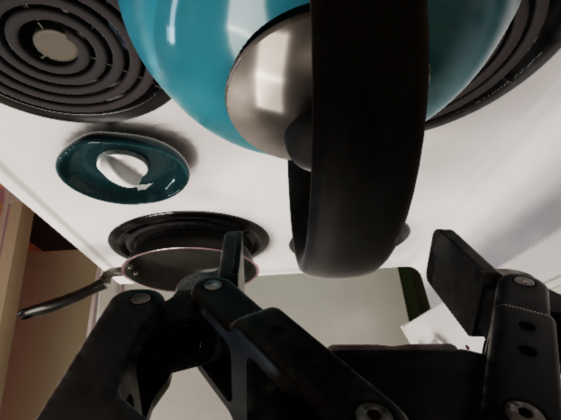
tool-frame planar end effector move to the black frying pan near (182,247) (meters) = left 0.124, then down 0.169
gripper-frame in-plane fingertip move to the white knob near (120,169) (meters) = left 0.162, then down 0.036
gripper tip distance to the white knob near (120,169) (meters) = 0.308
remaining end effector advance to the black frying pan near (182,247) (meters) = 0.358
